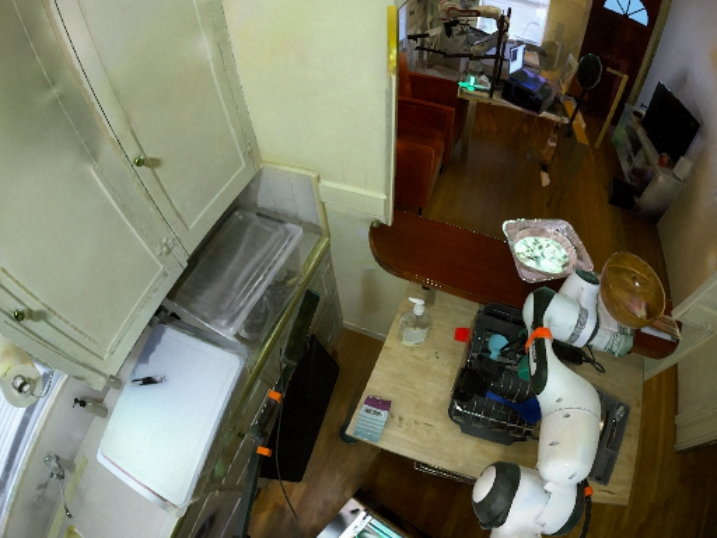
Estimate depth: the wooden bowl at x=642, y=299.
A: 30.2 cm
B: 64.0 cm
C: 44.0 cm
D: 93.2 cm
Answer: D
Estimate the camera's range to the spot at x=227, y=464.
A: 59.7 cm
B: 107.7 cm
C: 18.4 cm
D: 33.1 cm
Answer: B
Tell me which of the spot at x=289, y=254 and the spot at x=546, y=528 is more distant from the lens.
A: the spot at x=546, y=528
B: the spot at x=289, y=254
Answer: B
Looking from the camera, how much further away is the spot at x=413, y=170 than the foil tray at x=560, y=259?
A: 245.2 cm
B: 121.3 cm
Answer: B
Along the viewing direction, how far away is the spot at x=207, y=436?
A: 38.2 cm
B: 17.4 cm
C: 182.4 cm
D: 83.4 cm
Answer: D
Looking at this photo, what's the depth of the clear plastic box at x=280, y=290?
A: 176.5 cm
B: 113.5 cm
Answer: B
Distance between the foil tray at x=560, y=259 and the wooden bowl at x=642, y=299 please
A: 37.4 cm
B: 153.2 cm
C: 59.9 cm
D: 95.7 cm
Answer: A
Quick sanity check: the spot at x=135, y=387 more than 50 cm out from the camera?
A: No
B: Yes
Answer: B
